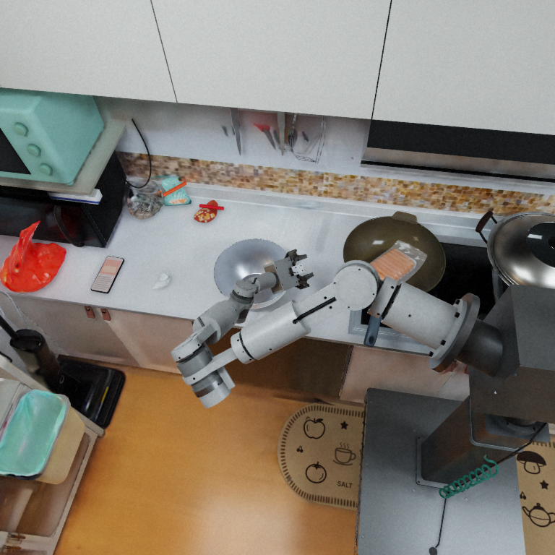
the point at (212, 11) depth (from camera) (feet): 3
the hanging waste bin at (49, 425) depth from viewpoint (feet): 6
the reddish-brown snack bag at (209, 214) distance from viewpoint (feet): 6
